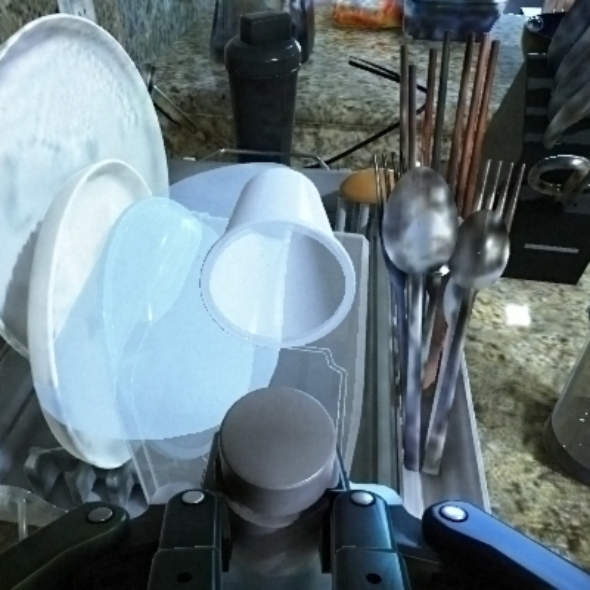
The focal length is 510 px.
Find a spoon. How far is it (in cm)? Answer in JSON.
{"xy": [419, 242], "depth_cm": 30.2}
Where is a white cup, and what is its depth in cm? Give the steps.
Location: (255, 291)
Edge pixels: (245, 341), (321, 203)
Apparent span = √((321 - 245)² + (341 - 203)²) = 158 px
True span ≈ 8.6 cm
Depth = focal length × true span / apparent span = 510 × 8.6 / 158 = 27.8 cm
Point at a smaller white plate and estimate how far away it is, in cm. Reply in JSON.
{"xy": [70, 258], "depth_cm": 29.2}
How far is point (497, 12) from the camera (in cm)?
83.8
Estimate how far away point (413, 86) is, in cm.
33.6
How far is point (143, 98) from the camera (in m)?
0.456
